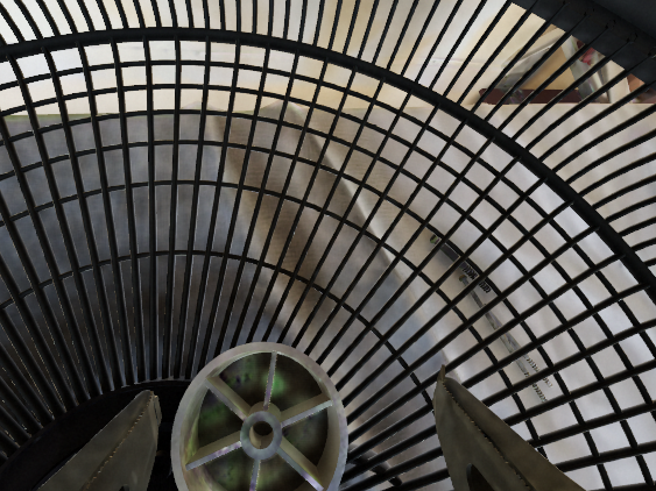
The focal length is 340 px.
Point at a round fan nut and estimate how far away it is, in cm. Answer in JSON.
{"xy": [266, 413], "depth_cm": 10.5}
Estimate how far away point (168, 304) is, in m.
0.128
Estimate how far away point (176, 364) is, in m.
0.124
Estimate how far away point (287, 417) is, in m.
0.108
